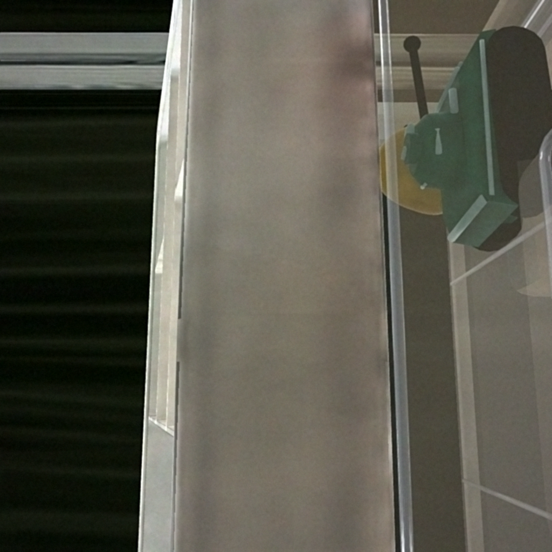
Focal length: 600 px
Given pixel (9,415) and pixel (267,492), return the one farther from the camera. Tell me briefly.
Of pixel (9,415) and pixel (267,492), the camera is farther from pixel (9,415).

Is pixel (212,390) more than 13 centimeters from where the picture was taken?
no

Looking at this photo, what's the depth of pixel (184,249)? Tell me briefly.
Pixel (184,249) has a depth from the camera of 8.5 centimeters.

